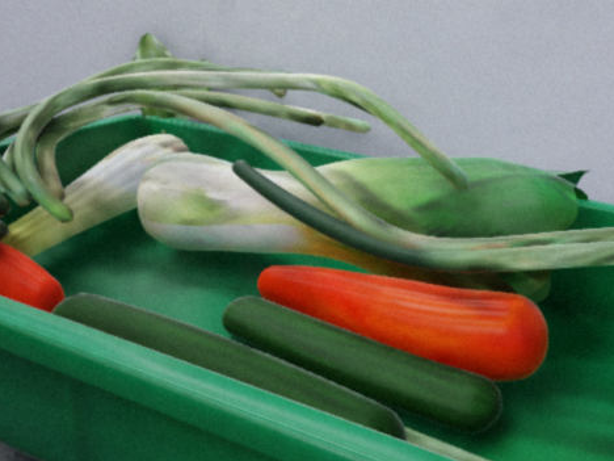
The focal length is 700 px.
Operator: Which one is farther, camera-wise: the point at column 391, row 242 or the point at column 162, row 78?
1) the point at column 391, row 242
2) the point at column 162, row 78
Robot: 2)
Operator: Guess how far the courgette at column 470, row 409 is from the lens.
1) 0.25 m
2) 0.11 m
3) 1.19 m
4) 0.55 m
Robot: 1)
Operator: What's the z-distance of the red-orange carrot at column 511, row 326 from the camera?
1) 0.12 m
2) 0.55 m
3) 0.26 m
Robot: 3)
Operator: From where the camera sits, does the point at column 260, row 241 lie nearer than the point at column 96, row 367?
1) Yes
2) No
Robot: 2)
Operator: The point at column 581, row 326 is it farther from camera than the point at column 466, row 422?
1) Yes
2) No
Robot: 1)
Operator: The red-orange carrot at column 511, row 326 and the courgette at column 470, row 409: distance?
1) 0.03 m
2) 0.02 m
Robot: 1)
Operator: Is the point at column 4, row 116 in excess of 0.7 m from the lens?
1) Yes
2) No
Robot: 2)
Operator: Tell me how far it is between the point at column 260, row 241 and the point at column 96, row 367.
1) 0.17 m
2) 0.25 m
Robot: 1)
